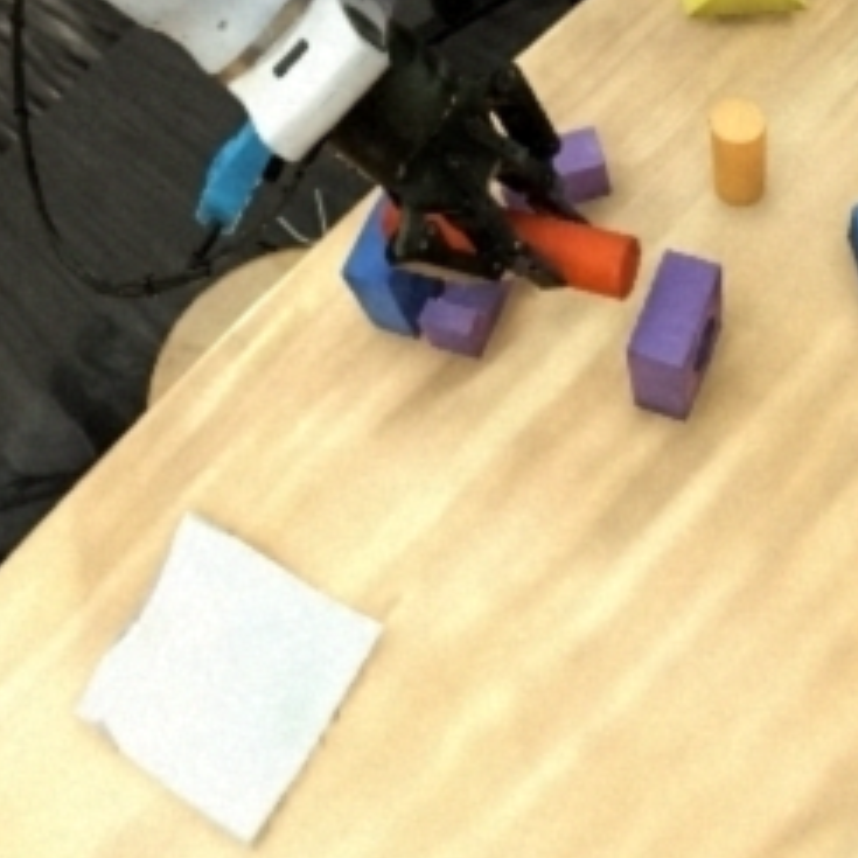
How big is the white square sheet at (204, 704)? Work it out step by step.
Actual span ≈ 16.8 cm
Opposite edges: (160, 780), (285, 571)
Span in pixels = √((285 - 160)² + (780 - 571)²) = 244 px
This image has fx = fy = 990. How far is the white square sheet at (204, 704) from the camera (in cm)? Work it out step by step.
Distance = focal length × actual span / span in pixels = 990 × 16.8 / 244 = 68.2 cm
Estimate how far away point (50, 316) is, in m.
2.215
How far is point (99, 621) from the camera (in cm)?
70.8
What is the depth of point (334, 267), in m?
0.741
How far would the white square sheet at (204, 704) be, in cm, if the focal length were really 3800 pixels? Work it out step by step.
Distance = focal length × actual span / span in pixels = 3800 × 16.8 / 244 = 261.6 cm
